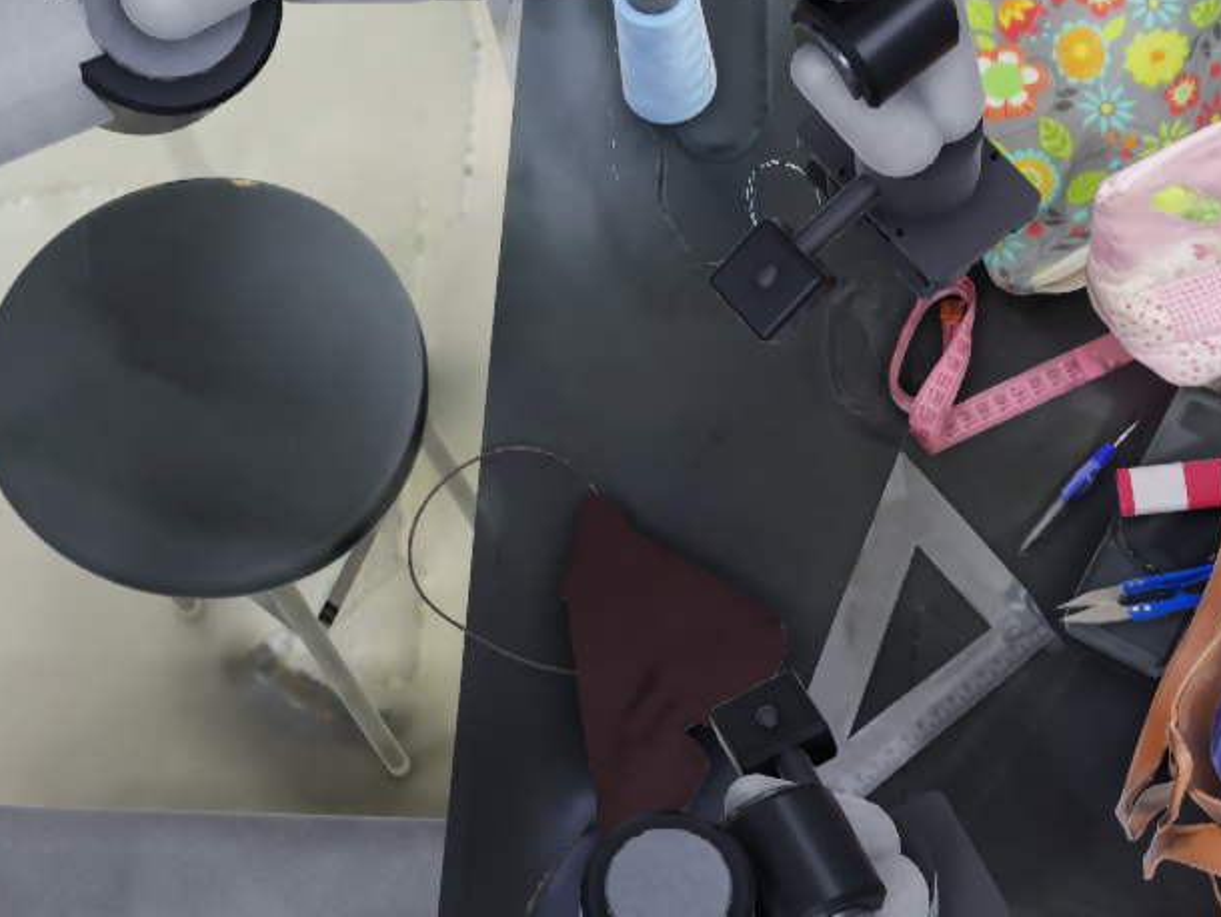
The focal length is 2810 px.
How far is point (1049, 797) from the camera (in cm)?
137.3
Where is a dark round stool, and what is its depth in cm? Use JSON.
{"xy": [135, 445], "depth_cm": 181.8}
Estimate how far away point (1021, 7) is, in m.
1.472
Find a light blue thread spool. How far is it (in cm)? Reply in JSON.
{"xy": [657, 53], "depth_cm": 143.6}
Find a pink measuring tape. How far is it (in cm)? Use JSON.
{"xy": [1069, 369], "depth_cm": 145.1}
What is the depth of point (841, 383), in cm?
145.5
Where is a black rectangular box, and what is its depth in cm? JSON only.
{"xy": [1143, 551], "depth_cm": 138.4}
